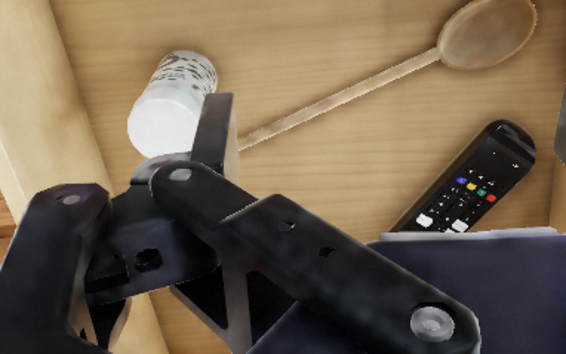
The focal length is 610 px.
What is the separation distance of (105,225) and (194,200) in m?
0.016

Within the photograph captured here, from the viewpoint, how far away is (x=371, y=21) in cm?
37.8

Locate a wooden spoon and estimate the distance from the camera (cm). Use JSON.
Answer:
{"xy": [488, 27], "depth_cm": 37.6}

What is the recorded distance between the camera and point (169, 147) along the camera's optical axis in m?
0.336

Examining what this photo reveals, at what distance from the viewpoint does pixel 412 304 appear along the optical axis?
7.7 cm

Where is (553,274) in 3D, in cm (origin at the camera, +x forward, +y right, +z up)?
(9.0, 4.0, -1.5)

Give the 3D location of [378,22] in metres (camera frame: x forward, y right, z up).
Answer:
(0.378, 0.060, 0.097)

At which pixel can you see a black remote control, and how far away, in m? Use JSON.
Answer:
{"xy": [510, 150], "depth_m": 0.403}

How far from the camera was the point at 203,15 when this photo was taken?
37.6 centimetres

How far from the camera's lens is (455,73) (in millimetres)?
396

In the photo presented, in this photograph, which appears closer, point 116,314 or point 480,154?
point 116,314

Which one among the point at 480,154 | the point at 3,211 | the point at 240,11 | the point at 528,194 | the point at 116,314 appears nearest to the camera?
the point at 116,314

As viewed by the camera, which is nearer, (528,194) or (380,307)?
(380,307)

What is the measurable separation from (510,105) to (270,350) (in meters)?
0.372

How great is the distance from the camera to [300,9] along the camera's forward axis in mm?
374

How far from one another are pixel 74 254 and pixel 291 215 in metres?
0.034

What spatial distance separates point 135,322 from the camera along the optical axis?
1.526ft

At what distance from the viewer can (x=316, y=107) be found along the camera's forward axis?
1.314 feet

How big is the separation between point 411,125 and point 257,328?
1.094 ft
